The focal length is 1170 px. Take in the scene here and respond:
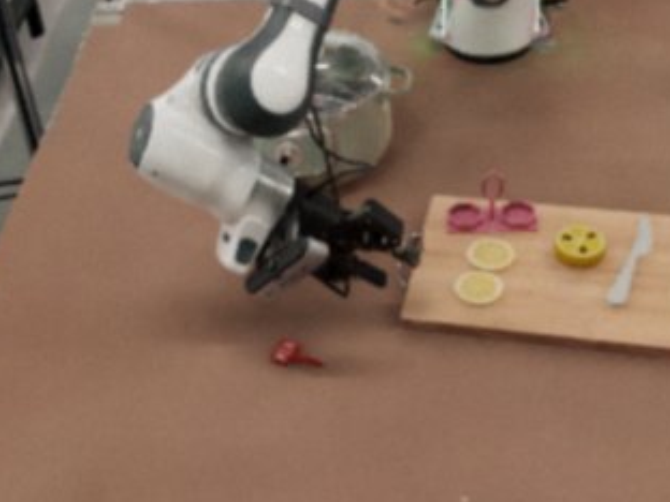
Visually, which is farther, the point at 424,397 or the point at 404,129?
the point at 404,129

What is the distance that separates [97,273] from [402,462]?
1.671ft

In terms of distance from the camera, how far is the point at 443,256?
148.3cm

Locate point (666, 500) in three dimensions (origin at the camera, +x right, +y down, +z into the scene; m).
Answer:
(0.339, 0.256, 1.206)

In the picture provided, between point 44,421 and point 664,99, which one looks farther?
point 664,99

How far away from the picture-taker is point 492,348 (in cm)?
138.3

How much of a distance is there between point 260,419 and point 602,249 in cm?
47.0

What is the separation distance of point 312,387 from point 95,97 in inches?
28.91

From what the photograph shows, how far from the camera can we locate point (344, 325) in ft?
4.685

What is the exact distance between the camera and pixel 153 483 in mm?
1260

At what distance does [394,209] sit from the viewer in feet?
5.222

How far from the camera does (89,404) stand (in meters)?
1.354

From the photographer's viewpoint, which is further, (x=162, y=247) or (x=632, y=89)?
(x=632, y=89)

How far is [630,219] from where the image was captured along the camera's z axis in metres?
1.514

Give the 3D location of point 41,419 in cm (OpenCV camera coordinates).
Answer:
(-34.0, 19.6, 134.0)

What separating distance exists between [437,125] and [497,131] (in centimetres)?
8.9

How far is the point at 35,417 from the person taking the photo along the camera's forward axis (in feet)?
4.407

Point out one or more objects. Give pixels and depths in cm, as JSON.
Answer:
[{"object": "wooden cutting board", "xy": [656, 305], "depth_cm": 139.3}, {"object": "lemon", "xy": [585, 252], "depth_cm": 145.4}]
